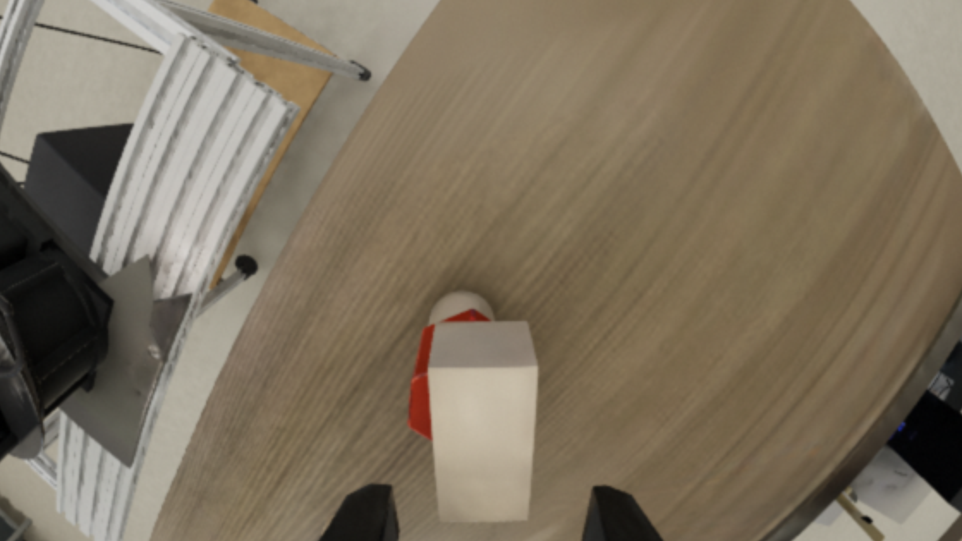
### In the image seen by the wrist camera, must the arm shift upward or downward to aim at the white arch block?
up

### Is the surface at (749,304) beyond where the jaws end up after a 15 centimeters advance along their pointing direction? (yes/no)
no

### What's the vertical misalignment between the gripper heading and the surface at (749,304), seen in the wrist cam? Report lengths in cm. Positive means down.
-0.8

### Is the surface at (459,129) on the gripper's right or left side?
left

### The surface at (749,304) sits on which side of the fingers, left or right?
right

